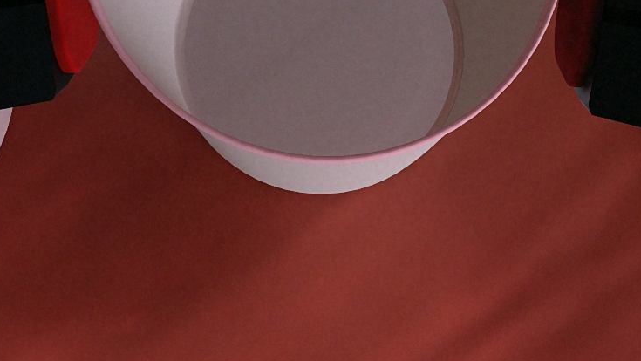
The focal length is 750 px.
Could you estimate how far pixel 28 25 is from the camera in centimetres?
13.1

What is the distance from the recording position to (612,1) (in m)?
0.13

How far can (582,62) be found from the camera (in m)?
0.14

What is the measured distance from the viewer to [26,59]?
13.3cm

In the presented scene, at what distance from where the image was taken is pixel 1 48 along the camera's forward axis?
130 millimetres

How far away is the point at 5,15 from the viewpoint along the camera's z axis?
128 mm

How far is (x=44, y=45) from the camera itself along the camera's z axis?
13.3 centimetres

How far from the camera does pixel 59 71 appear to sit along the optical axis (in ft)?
0.46

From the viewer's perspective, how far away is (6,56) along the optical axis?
0.429 ft
